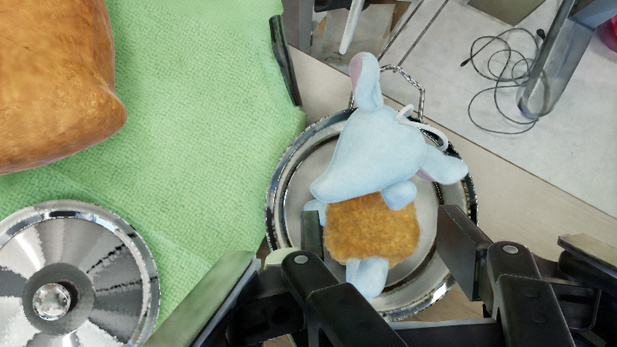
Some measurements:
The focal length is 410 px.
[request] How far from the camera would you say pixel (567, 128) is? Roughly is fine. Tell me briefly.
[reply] Its depth is about 37 inches.
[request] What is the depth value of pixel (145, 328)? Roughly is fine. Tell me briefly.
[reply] I'd say 8 inches.
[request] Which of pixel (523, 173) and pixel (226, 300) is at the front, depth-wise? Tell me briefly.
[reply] The nearer one is pixel (226, 300).
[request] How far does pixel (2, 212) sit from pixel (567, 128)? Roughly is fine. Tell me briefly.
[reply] approx 42 inches
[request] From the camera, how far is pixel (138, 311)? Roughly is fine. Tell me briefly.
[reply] Maybe 8 inches.
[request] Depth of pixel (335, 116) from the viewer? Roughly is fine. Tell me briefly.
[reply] Maybe 8 inches.
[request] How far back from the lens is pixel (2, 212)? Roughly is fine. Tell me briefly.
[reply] I'd estimate 8 inches.
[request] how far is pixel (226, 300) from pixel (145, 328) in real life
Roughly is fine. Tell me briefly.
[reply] About 5 inches apart.
